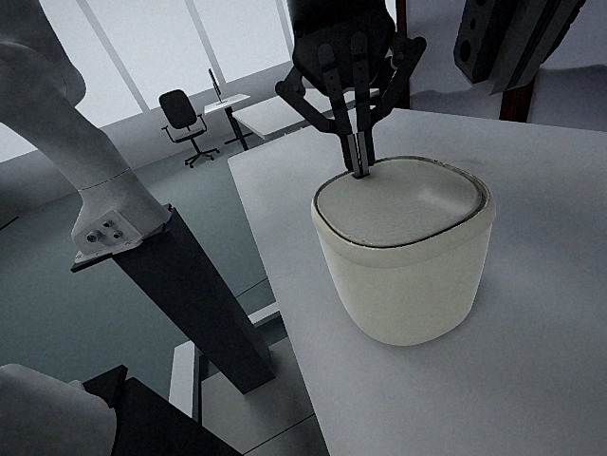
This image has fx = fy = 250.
[request] Which of the cream trash bin seen at <418, 275> or the surface at <472, 98> is the shorter distance from the camera?
[reply] The cream trash bin seen at <418, 275>.
[request] is the surface at <550, 218> nearer to camera compared to the surface at <344, 25>
[reply] No.
[request] How far does the camera sit from the surface at <402, 382> (centimeters)? Roughly is fine. Don't use digits.
[reply] Twenty-one centimetres.
[request] Which would the camera see as farther away: the surface at <54, 156> or the surface at <511, 202>?
[reply] The surface at <54, 156>.
[request] Depth reading at the surface at <407, 23> (centimeters)? Roughly is fine. Don't use digits.
[reply] Ninety-six centimetres.
